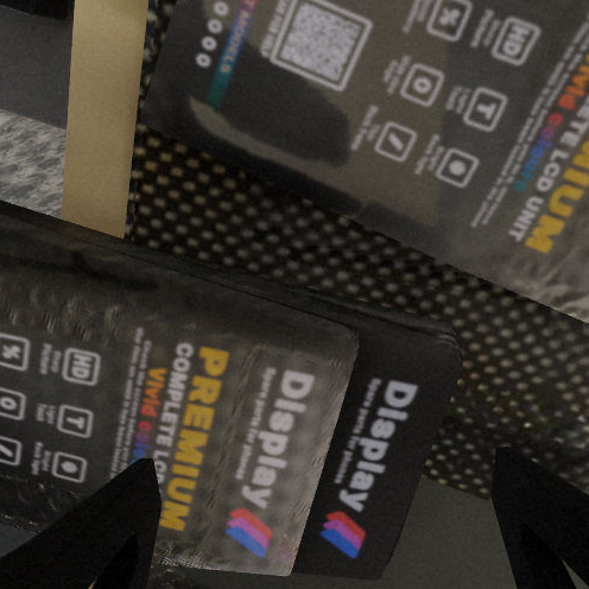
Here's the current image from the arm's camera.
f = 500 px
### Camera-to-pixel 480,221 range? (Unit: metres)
0.168 m

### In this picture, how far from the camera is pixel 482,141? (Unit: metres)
0.157 m

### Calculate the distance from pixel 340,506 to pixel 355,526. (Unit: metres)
0.010 m

